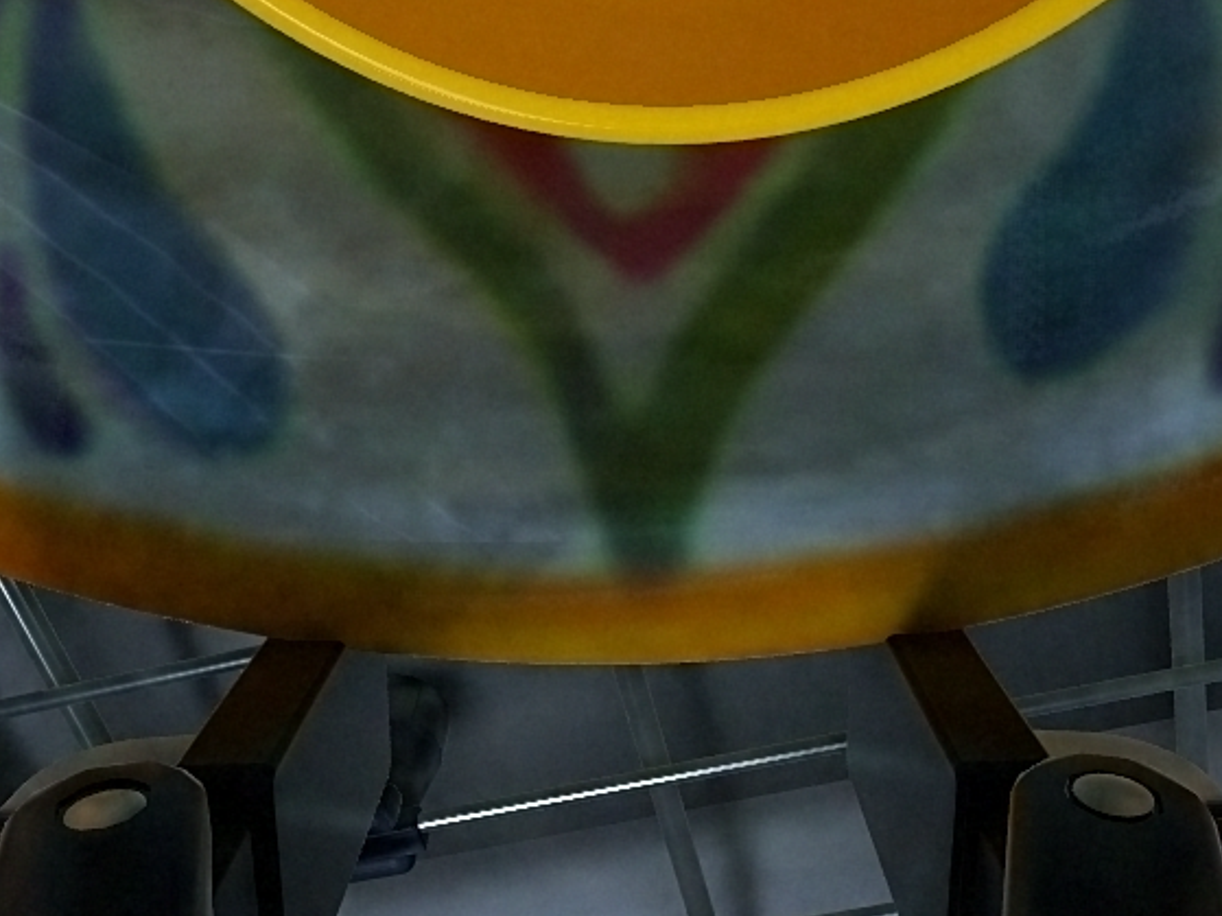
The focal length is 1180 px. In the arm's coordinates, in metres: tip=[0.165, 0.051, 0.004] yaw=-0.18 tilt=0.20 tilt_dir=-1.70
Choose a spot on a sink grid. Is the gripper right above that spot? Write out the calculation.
Sink grid: at (385, 834)
Where the gripper would land: (620, 631)
Error right in the image ≈ -0.027 m
Error up in the image ≈ -0.025 m
Image right, in the arm's axes = (cos(yaw), sin(yaw)) = (cos(-0.18), sin(-0.18)) = (0.984, -0.179)
Image up, in the arm's axes = (-sin(yaw), cos(yaw)) = (0.179, 0.984)
Move = error right * image right + error up * image up = -0.027 * (0.984, -0.179) + (-0.025) * (0.179, 0.984) = (-0.031, -0.020) m
New position = tip + move = (0.165, 0.051) + (-0.031, -0.020) = (0.134, 0.031) m
Length of the move = sqrt((-0.031)^2 + (-0.020)^2) = 0.037 m
Lined up (within 0.02 m)? 0.037 >= 0.02, so no
